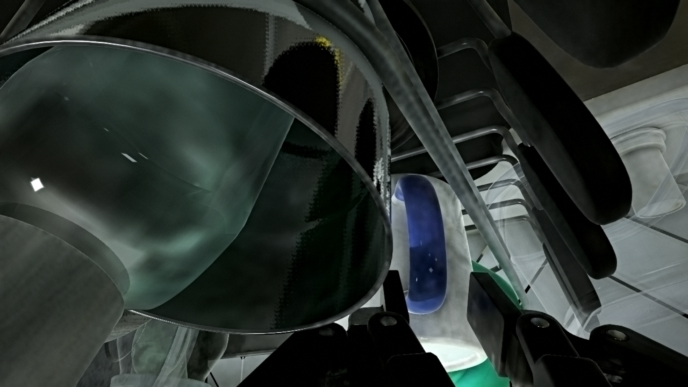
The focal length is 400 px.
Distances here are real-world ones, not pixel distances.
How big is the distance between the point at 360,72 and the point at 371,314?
0.089 metres

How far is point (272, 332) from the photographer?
8.8cm

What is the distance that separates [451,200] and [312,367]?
0.159 m

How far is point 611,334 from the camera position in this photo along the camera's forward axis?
4.33 inches

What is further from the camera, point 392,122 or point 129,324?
point 392,122

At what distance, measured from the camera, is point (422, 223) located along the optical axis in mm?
169

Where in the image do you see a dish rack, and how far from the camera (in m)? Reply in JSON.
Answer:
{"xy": [560, 151], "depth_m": 0.095}

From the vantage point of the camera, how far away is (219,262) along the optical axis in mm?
102

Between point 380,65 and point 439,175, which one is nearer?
point 380,65

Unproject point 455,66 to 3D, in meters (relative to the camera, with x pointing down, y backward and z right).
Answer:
(-0.074, -0.236, 0.065)

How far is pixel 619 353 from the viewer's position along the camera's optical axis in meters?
0.104

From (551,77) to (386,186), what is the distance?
2.33 inches

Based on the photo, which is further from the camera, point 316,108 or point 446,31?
point 446,31

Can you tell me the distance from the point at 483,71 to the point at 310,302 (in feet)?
0.659

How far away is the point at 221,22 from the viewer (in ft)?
0.157

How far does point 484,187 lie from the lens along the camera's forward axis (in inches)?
10.00

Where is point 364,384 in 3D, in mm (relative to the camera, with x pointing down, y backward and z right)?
(53, -112, 6)

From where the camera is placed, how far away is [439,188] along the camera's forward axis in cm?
23.4
